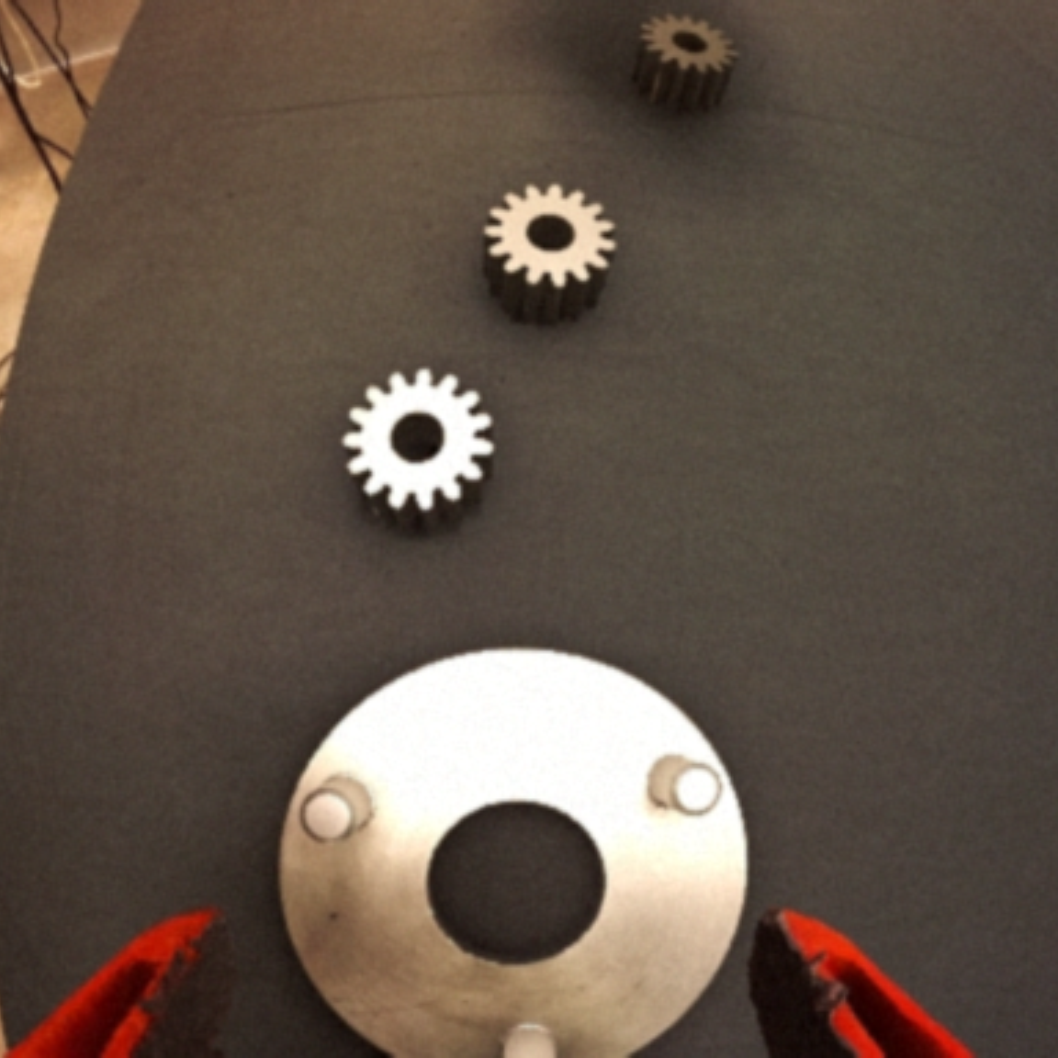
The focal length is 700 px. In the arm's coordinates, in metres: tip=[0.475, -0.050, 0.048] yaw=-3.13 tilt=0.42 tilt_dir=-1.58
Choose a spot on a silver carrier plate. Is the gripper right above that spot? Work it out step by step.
Silver carrier plate: pixel (409, 767)
Spot straight below the gripper: (487, 808)
Offset right in the picture ≈ -0.022 m
Offset up in the picture ≈ 0.013 m
Picture right, in the arm's axes = (cos(yaw), sin(yaw)) = (cos(-3.13), sin(-3.13)) = (-1.000, -0.012)
Picture up, in the arm's axes = (-sin(yaw), cos(yaw)) = (0.012, -1.000)
Move = offset right × picture right + offset up × picture up = -0.022 × (-1.000, -0.012) + 0.013 × (0.012, -1.000) = (0.022, -0.013) m
New position = tip + move = (0.475, -0.050) + (0.022, -0.013) = (0.497, -0.063) m
Length of the move = √(0.022² + (-0.013)²) = 0.026 m
Lined up (within 0.02 m)? 0.026 ≥ 0.02, so no
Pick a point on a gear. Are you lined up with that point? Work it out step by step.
Gear: pixel (422, 483)
Spot straight below the gripper: (487, 808)
Offset right in the picture ≈ -0.018 m
Offset up in the picture ≈ 0.090 m
Picture right, in the arm's axes = (cos(yaw), sin(yaw)) = (cos(-3.13), sin(-3.13)) = (-1.000, -0.012)
Picture up, in the arm's axes = (-sin(yaw), cos(yaw)) = (0.012, -1.000)
Move = offset right × picture right + offset up × picture up = -0.018 × (-1.000, -0.012) + 0.090 × (0.012, -1.000) = (0.019, -0.090) m
New position = tip + move = (0.475, -0.050) + (0.019, -0.090) = (0.494, -0.140) m
Length of the move = √(0.019² + (-0.090)²) = 0.092 m
Lined up (within 0.02 m)? 0.092 ≥ 0.02, so no
